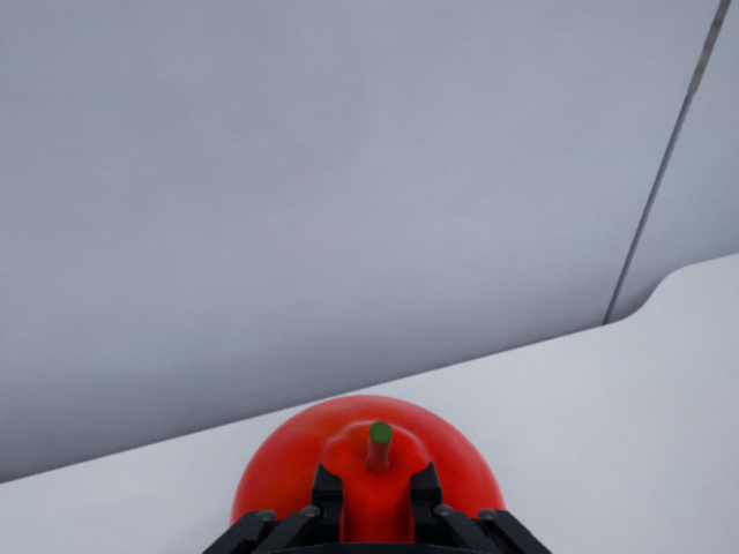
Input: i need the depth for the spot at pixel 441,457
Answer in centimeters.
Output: It's 18.6 centimeters away.
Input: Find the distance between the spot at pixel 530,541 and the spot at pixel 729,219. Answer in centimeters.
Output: About 28.6 centimeters apart.
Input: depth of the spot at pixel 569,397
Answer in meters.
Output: The camera is 0.316 meters from the spot at pixel 569,397.
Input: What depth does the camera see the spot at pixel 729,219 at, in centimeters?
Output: Its depth is about 36.3 centimeters.
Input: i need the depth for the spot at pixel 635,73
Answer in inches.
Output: About 10.7 inches.
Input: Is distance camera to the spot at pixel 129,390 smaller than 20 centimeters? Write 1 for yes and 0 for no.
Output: 0
